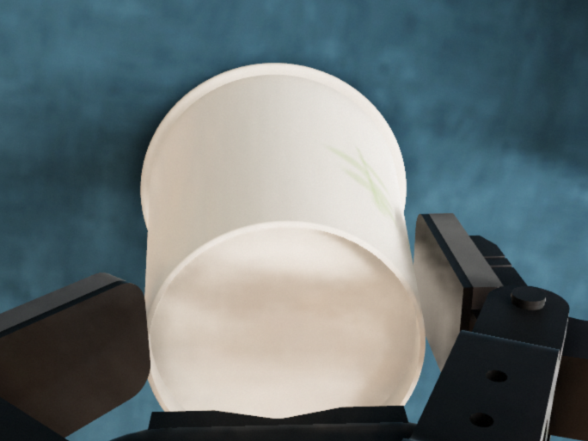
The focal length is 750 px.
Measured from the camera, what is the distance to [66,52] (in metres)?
0.196

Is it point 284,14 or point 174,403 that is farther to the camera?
point 284,14

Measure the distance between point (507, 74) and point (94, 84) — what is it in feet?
0.365

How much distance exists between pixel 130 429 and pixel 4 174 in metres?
0.090

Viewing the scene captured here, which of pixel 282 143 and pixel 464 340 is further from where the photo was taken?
pixel 282 143

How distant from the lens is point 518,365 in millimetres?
88

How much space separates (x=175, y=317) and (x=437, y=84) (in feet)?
0.346

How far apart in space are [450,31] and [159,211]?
0.307ft

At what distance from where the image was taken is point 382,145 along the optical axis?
0.193 m

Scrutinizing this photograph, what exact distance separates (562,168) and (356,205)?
3.96 inches

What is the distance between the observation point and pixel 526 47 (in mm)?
201

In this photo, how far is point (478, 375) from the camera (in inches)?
3.39

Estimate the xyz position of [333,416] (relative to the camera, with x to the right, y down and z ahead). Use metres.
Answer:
(0.005, 0.024, 0.090)

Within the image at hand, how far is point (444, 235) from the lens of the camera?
14.1 centimetres

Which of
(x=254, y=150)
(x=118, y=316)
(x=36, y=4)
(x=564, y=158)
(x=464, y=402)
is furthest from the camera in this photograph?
(x=564, y=158)

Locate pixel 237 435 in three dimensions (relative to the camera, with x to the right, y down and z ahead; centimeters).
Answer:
(-0.6, 2.5, 8.5)

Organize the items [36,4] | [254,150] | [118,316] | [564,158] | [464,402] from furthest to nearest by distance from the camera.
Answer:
1. [564,158]
2. [36,4]
3. [254,150]
4. [118,316]
5. [464,402]

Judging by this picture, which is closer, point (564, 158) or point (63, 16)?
point (63, 16)

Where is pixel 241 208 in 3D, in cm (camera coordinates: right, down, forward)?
(-0.9, -0.2, 13.0)

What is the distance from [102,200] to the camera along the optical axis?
211 millimetres

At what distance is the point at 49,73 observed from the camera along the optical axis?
0.647ft

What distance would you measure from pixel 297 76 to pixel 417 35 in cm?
3.4

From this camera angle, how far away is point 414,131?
0.208m
